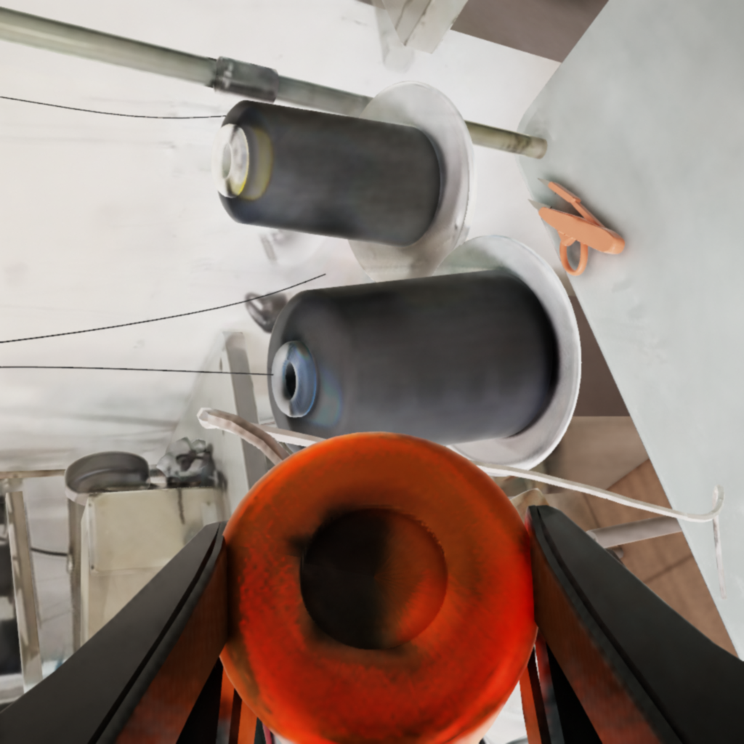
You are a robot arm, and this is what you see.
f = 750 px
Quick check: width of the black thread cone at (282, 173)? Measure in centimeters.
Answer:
6.7 centimeters
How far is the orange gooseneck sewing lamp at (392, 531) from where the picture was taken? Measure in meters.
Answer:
0.091 meters
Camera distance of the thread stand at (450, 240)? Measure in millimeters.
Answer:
465 millimeters
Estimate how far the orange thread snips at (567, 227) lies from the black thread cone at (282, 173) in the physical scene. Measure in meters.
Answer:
0.290 meters
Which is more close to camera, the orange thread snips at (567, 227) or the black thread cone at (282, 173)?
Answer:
the black thread cone
